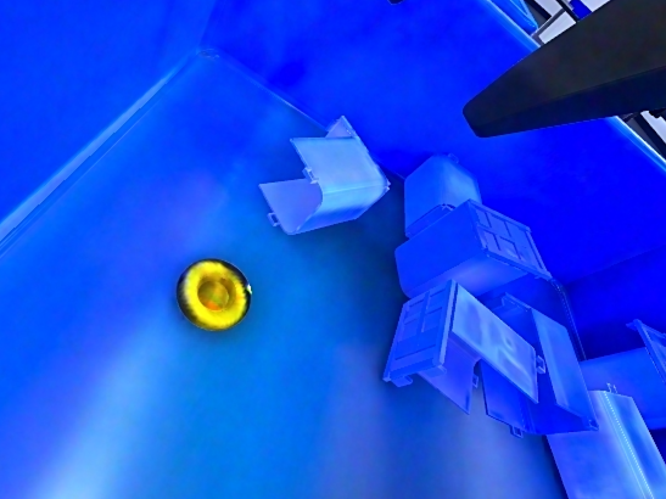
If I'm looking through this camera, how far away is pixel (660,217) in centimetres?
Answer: 20.8 centimetres.
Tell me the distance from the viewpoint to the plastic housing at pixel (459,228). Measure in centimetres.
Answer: 14.3 centimetres.
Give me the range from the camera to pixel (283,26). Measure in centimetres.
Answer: 15.5 centimetres.
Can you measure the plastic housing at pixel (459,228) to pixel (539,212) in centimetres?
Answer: 9.6 centimetres.
